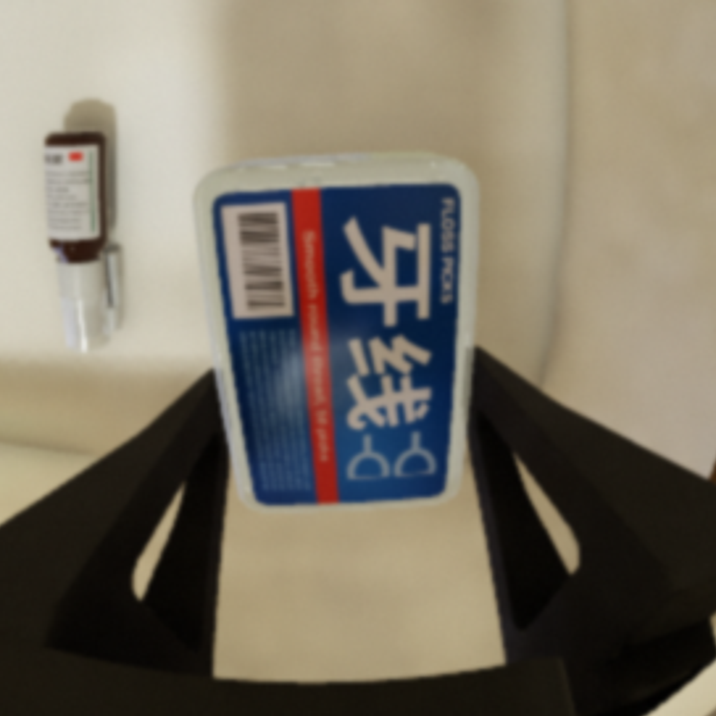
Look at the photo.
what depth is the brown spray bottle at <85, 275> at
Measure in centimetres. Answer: 16.7 cm
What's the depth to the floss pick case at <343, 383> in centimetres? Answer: 10.6 cm
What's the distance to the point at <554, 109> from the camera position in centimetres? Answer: 16.6 cm
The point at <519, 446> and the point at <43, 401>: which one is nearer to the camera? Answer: The point at <519, 446>
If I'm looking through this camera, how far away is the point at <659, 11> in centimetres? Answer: 9.6 cm
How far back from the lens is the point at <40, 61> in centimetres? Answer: 14.5 cm
